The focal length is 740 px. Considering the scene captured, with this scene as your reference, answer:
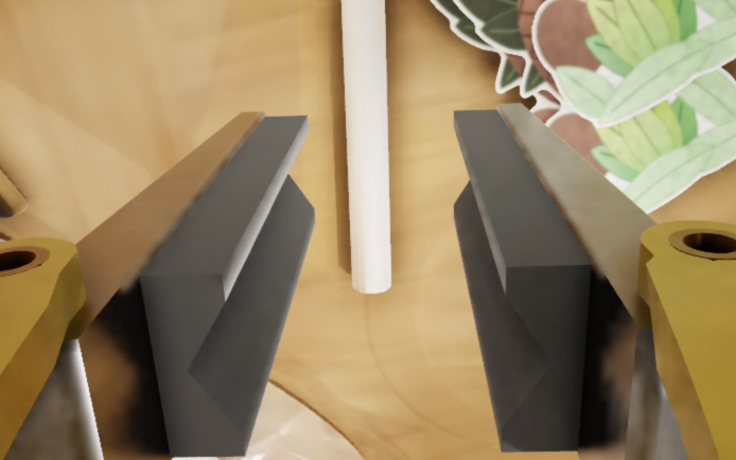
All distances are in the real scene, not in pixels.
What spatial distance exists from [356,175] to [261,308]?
4.16 inches

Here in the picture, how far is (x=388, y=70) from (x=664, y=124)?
7.3 centimetres

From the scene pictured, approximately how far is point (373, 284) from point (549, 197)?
123mm

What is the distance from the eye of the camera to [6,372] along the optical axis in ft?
0.137

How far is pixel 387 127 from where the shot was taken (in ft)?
0.640

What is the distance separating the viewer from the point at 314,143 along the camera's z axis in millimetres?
203

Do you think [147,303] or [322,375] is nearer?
[147,303]

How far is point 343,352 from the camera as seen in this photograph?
0.724ft

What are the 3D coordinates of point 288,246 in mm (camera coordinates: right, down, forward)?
(-12, 3, 113)

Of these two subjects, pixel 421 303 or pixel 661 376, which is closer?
pixel 661 376

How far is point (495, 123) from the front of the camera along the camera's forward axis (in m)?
0.117

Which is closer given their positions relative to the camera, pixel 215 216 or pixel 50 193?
pixel 215 216

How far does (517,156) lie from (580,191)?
1.9 centimetres

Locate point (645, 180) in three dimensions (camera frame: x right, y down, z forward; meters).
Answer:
(0.073, -0.013, 0.193)

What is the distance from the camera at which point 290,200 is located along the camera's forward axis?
12.5 cm

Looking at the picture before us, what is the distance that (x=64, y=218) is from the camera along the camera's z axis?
0.695 ft

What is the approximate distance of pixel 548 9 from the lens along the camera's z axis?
18.0 cm
